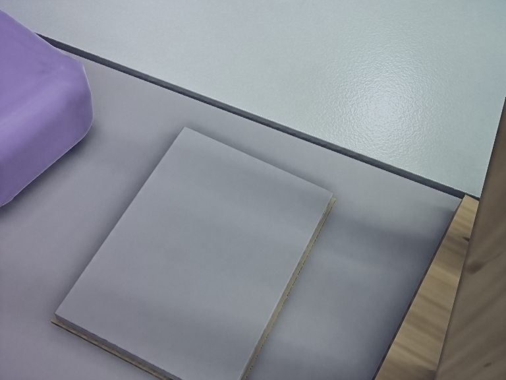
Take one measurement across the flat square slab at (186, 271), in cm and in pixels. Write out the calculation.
True size ≈ 14.8 cm
Edges: (138, 367), (246, 153)
Size in the image = √((246 − 138)² + (367 − 153)²) = 240 px
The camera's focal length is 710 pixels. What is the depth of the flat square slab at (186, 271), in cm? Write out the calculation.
Depth = focal length × true size ÷ size in the image = 710 × 14.8 ÷ 240 = 43.8 cm
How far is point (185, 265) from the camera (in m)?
0.405
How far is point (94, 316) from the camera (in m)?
0.384
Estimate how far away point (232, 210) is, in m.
0.427
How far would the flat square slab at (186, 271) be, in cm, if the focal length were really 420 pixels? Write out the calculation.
Depth = focal length × true size ÷ size in the image = 420 × 14.8 ÷ 240 = 25.9 cm
